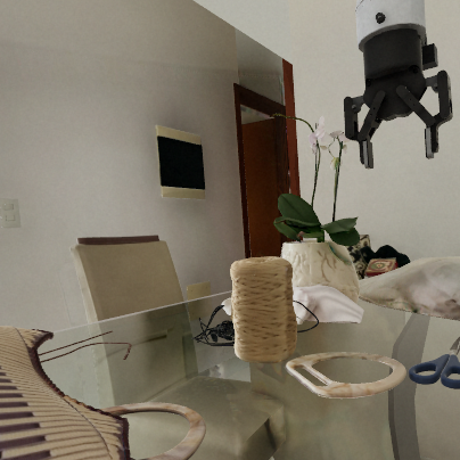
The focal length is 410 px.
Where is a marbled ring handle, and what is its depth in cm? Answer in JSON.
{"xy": [363, 389], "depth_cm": 44.3}
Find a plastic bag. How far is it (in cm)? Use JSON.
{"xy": [427, 285], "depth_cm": 81.7}
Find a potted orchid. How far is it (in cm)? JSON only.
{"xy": [307, 270], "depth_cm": 88.1}
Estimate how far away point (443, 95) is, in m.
0.519
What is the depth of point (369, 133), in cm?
59.5
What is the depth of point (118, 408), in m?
0.441
